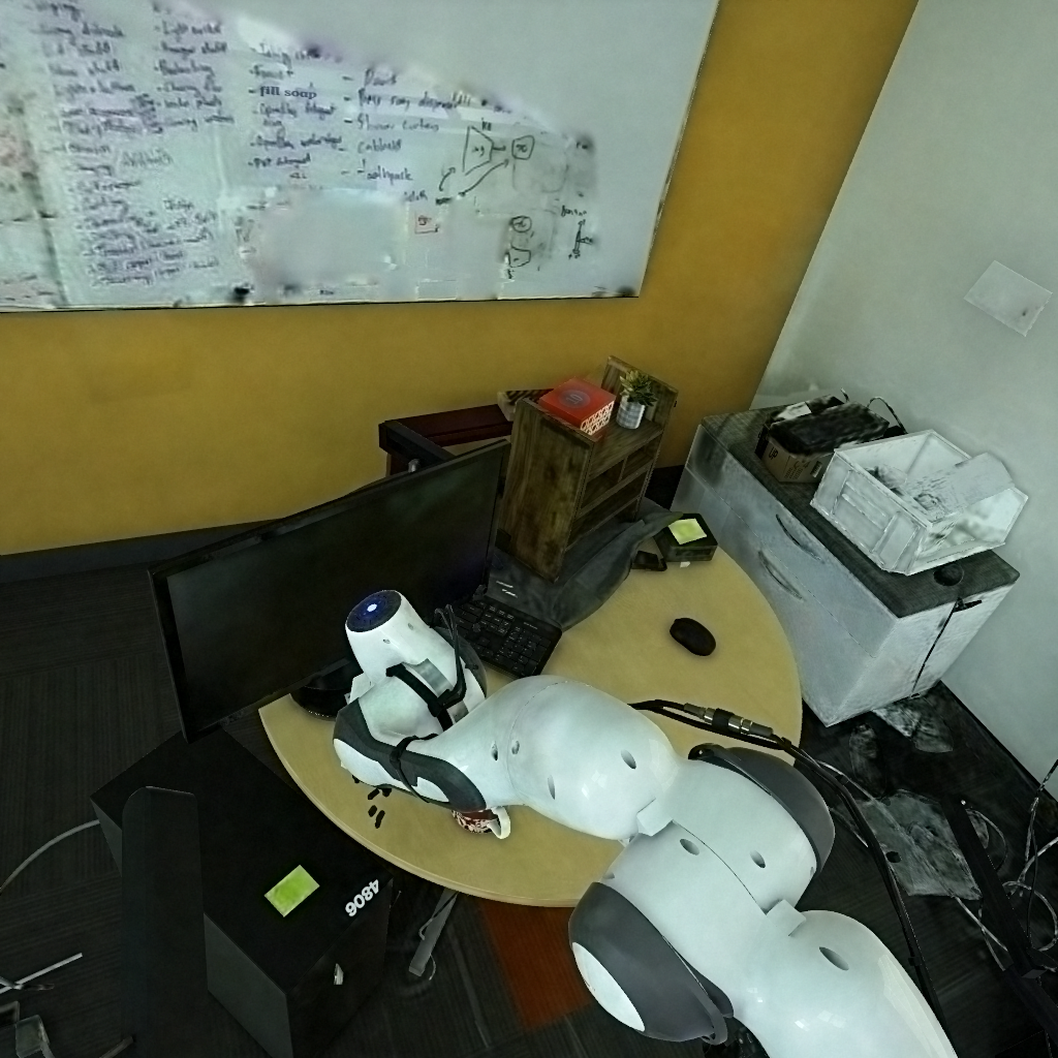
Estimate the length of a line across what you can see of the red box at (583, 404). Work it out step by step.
True size ≈ 12.8 cm
Edges: (556, 387), (609, 421)
Size in the image = √((609 - 556)² + (421 - 387)²) = 63 px
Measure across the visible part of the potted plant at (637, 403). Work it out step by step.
True size ≈ 11.4 cm
Edges: (635, 428), (640, 374)
Size in the image = √((640 - 635)² + (428 - 374)²) = 54 px
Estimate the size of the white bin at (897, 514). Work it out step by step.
True size ≈ 54.6 cm
Edges: (829, 463), (1004, 541)
Size in the image = √((1004 - 829)² + (541 - 463)²) = 192 px
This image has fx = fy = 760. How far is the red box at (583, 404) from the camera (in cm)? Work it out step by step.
Distance = focal length × true size / size in the image = 760 × 12.8 / 63 = 154.4 cm
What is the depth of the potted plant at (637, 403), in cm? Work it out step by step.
Distance = focal length × true size / size in the image = 760 × 11.4 / 54 = 160.4 cm
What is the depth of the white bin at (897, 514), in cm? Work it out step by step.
Distance = focal length × true size / size in the image = 760 × 54.6 / 192 = 216.1 cm
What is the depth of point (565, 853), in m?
1.141
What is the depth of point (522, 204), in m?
2.098
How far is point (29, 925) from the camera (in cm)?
158.8
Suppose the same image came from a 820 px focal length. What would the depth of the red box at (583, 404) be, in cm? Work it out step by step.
Distance = focal length × true size / size in the image = 820 × 12.8 / 63 = 166.6 cm
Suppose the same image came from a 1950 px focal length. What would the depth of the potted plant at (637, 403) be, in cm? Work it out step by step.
Distance = focal length × true size / size in the image = 1950 × 11.4 / 54 = 411.7 cm
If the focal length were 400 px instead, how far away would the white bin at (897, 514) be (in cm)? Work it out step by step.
Distance = focal length × true size / size in the image = 400 × 54.6 / 192 = 113.8 cm
